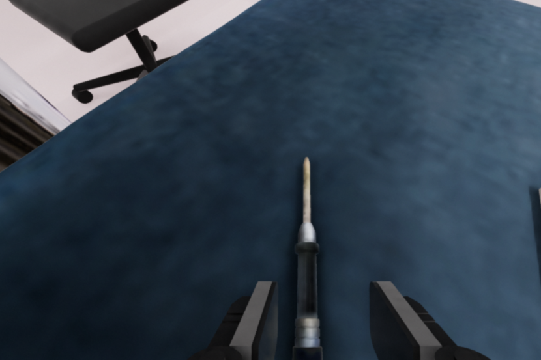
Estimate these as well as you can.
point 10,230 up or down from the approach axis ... up
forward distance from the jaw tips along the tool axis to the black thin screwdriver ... 1.2in
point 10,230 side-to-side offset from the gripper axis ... 7.3in to the left
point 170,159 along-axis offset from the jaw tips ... 3.8in
